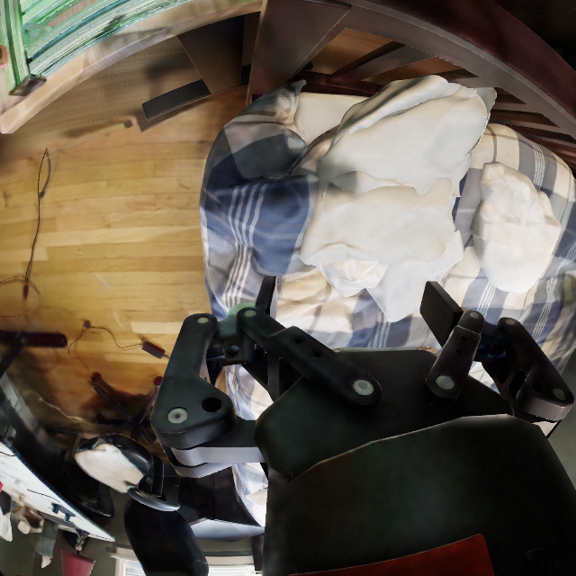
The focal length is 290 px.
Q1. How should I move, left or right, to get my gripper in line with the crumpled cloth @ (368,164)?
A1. right

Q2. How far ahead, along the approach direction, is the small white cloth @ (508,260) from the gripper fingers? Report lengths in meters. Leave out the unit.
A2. 0.223

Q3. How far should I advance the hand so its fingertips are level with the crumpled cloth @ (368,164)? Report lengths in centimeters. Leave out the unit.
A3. 18.3

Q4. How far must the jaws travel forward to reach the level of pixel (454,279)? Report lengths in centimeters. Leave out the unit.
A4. 31.6

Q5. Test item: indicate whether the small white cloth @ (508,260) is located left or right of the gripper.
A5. right

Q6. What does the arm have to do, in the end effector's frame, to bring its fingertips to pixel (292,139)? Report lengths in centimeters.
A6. left 3.9 / up 9.2 / forward 22.5

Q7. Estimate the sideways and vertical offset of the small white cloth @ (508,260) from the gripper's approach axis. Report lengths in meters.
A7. right 0.323 / down 0.058

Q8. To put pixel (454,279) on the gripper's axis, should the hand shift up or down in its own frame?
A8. down

